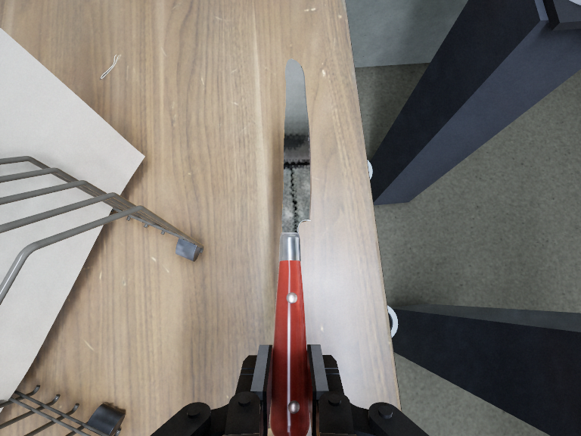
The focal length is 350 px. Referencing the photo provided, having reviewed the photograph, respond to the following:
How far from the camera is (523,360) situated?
497 millimetres

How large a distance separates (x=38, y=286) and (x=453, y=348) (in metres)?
0.721

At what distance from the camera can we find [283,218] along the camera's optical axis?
0.192 m

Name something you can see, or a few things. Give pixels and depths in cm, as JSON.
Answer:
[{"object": "red handled utensil", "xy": [296, 408], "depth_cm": 16.3}, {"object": "dark wire rack", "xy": [190, 249], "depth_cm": 32.8}]

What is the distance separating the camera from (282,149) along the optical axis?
0.370 meters

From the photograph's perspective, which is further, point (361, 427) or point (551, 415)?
point (551, 415)

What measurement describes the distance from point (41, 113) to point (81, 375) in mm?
238

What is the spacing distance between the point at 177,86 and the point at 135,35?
8.5 cm

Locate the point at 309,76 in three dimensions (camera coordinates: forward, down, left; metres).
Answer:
(0.390, -0.160, -0.022)

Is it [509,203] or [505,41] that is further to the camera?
[509,203]

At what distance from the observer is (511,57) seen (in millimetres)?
476

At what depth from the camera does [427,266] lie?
1212mm

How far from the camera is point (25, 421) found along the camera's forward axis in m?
0.311

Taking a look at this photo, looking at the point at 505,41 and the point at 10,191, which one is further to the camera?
the point at 505,41

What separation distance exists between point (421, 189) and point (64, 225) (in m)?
1.029

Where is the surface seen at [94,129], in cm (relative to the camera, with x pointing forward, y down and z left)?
(25.8, -6.6, 14.6)

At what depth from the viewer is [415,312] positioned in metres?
0.904

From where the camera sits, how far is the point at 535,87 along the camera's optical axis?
0.558 meters
